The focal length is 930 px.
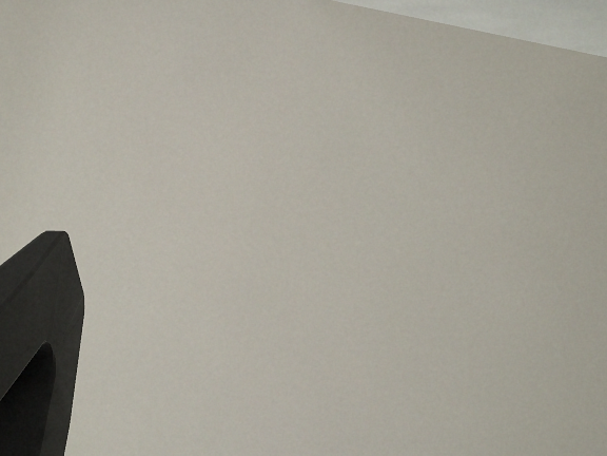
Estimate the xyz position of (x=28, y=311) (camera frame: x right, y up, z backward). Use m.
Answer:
(-0.031, -0.010, -0.107)

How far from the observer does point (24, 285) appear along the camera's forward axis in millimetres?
105

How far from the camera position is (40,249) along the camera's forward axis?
0.376ft

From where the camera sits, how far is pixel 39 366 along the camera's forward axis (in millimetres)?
116

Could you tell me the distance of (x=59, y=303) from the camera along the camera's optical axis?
0.119 metres

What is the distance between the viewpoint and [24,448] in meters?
0.112

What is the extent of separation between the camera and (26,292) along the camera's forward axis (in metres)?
0.106

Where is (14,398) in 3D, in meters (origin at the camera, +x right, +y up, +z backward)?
(-0.035, -0.021, -0.115)

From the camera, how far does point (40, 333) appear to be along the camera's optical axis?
111mm

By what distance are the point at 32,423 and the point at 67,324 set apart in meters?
0.014

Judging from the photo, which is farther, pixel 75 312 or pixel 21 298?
pixel 75 312

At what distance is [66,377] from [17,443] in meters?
0.012

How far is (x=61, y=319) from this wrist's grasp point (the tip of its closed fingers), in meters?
0.046

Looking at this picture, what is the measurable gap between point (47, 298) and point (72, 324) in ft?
0.037

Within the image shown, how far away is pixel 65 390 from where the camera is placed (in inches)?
4.77

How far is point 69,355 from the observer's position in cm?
12.3

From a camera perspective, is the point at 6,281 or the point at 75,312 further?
the point at 75,312

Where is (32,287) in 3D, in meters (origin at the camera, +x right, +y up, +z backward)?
(-0.031, -0.007, -0.108)

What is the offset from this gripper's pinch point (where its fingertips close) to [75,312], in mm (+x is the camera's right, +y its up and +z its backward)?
(-45, -6, -1)

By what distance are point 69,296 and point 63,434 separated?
0.70 inches

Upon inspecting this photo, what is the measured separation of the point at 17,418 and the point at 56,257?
0.020m
